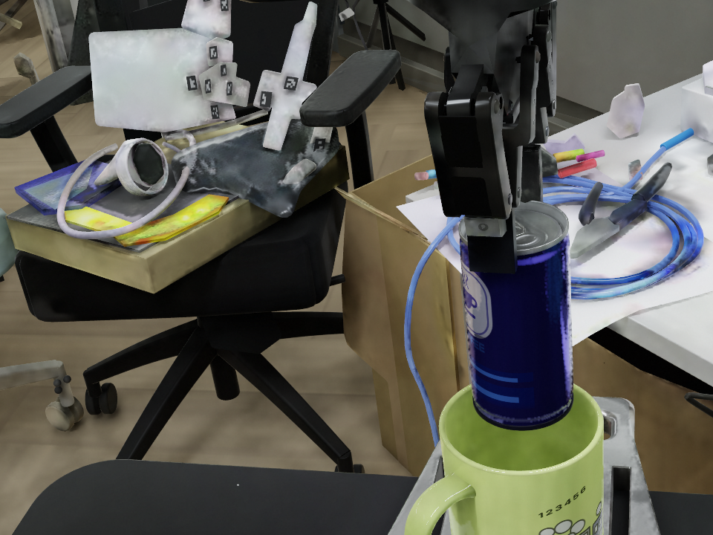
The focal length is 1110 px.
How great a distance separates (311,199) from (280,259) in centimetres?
14.7

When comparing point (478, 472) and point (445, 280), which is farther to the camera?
point (445, 280)

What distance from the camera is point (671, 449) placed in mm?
1276

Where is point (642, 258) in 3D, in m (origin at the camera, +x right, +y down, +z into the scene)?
(0.259, -0.008, 1.018)

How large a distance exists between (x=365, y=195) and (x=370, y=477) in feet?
3.339

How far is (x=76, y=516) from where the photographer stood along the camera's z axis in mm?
768

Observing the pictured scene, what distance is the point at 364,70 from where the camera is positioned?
1731 millimetres

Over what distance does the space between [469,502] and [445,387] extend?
108.8 centimetres

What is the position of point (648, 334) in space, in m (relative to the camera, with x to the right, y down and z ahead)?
(0.241, 0.055, 0.928)

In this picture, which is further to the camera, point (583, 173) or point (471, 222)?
point (583, 173)

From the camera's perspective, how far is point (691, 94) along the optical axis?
3.954ft

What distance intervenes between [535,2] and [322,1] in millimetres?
1530

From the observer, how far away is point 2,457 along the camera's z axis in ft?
6.830

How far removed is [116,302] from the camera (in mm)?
1723

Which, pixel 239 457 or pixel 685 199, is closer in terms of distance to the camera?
pixel 685 199

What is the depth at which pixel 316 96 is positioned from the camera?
1.663 metres

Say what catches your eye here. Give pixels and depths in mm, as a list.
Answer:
- blue can (540, 381): 546 mm
- black chair (239, 336): 1786 mm
- pliers (620, 215): 1053 mm
- shallow carton (171, 231): 1594 mm

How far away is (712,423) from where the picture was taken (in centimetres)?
121.4
